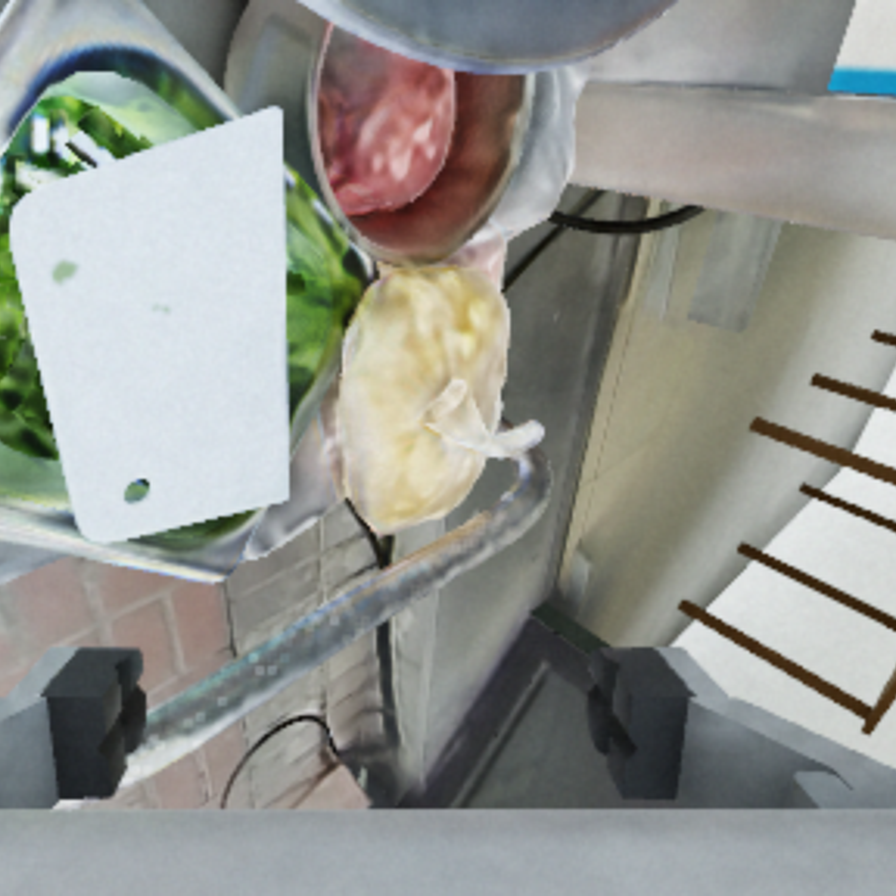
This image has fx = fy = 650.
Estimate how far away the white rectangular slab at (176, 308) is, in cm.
23.5
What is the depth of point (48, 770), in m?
0.10
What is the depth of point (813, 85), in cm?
31.3
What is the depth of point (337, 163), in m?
0.26
